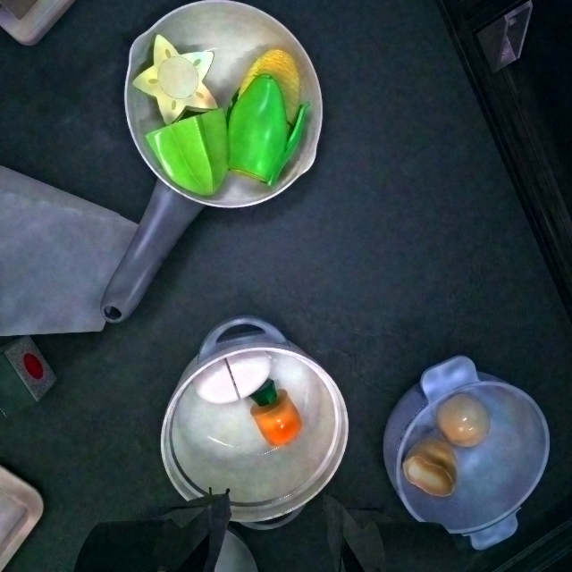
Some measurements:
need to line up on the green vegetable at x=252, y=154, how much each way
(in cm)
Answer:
1.6 cm left; 17.3 cm up.
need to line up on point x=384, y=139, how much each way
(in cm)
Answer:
7.5 cm right; 20.6 cm up.
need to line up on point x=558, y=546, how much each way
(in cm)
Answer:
24.7 cm right; 12.5 cm down.
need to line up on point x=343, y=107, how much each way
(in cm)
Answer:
4.4 cm right; 22.4 cm up.
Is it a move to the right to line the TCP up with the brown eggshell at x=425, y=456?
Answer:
Yes.
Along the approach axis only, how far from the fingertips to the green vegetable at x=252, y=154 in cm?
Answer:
6.0 cm.
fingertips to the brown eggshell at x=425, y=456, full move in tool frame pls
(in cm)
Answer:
10.9 cm right; 2.6 cm down; 14.6 cm forward.
